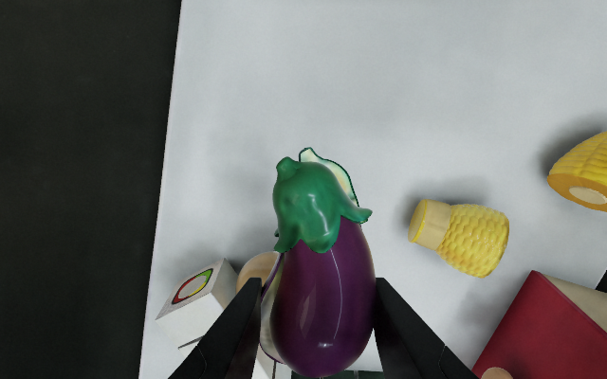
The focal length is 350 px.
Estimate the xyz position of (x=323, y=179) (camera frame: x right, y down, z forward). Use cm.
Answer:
(0.6, -0.3, 10.2)

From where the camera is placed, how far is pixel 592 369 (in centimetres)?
16.2

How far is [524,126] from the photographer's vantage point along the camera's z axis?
18.9 centimetres

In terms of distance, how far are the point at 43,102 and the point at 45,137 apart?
0.065 feet

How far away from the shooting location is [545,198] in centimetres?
20.2

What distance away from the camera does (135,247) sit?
22.4 cm

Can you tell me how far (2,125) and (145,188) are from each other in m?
0.085

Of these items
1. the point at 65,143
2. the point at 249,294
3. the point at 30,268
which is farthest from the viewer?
the point at 30,268

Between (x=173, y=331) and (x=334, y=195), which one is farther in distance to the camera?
(x=173, y=331)

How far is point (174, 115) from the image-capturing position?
0.188m

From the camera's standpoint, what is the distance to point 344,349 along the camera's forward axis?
110mm

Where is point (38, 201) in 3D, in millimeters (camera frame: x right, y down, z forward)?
(-161, 7, 214)

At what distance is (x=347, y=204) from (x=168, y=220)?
138 mm

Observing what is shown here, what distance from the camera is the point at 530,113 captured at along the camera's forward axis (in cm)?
18.6

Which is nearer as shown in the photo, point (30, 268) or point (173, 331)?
point (173, 331)

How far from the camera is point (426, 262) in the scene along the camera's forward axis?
0.216 meters

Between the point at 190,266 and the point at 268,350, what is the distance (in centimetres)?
11.0
